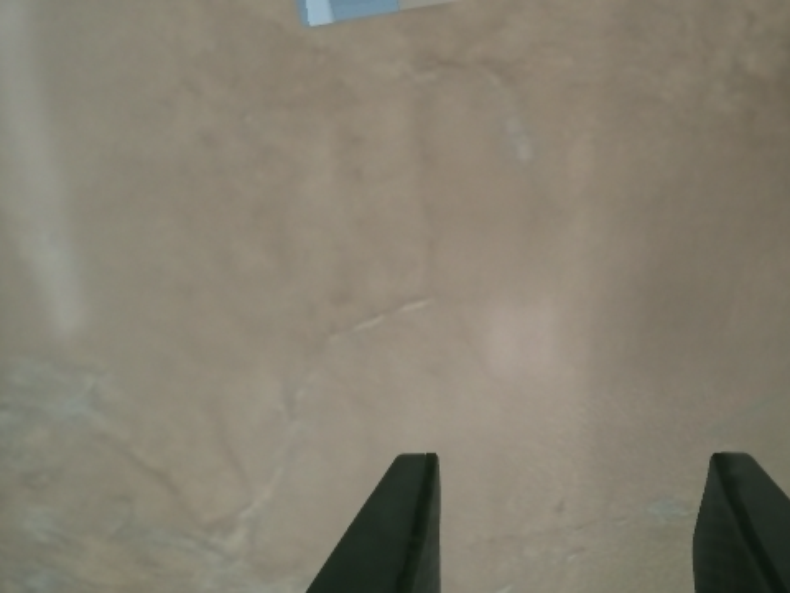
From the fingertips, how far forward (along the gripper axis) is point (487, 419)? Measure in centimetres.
9.3 cm

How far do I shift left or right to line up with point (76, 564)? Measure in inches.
left 4.0 in

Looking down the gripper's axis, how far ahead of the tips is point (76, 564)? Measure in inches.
3.2 in

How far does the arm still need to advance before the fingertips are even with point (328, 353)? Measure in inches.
3.6 in

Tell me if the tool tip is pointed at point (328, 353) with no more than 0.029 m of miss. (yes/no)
no

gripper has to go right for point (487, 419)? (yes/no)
no

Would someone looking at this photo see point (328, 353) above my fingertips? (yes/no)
yes

